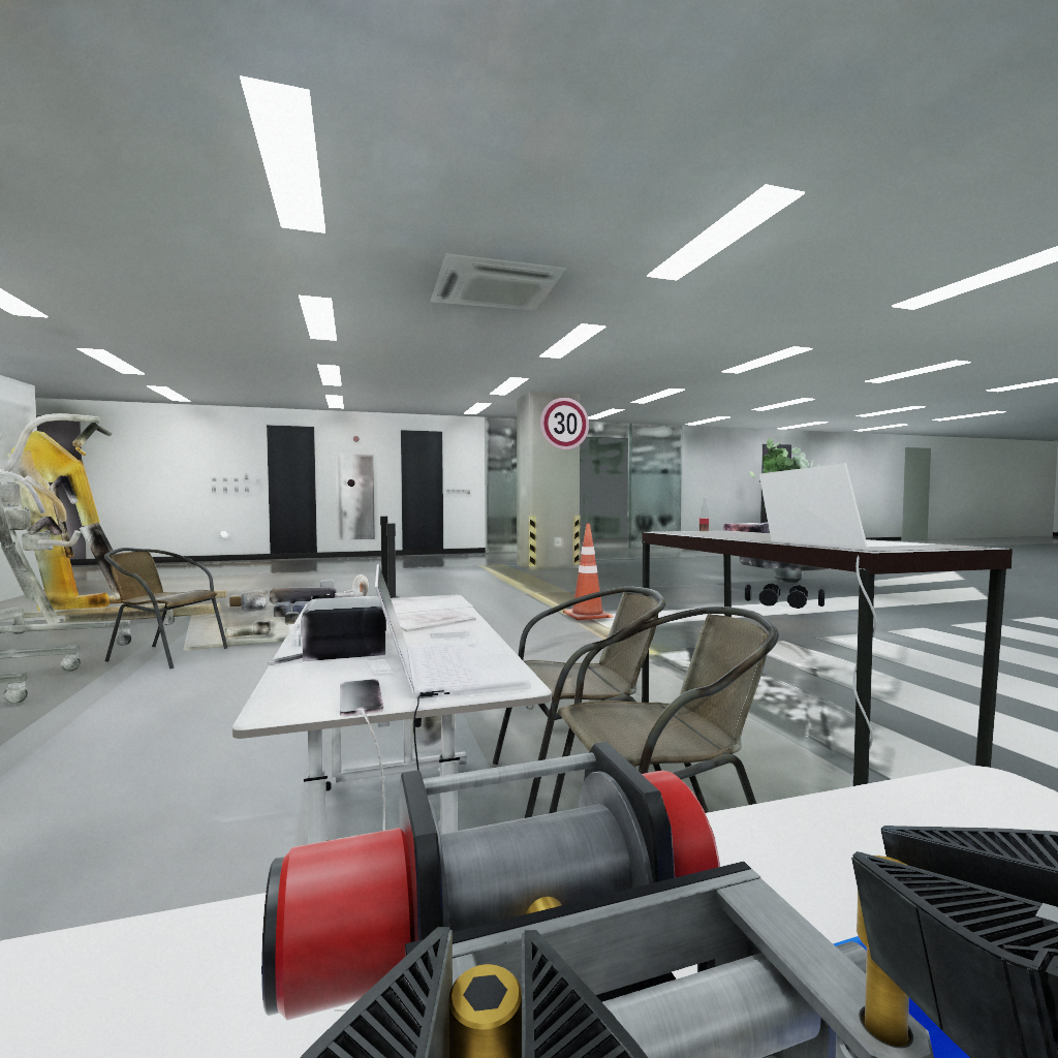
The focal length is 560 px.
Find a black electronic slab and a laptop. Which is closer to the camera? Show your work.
Black electronic slab: at (350, 690), depth: about 113.1 cm
Laptop: at (425, 663), depth: about 129.7 cm
Comparison: 113.1 < 129.7
Closer: black electronic slab
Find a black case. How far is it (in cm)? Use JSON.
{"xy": [352, 631], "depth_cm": 138.8}
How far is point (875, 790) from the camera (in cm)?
64.2
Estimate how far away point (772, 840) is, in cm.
54.9
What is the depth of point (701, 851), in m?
0.269
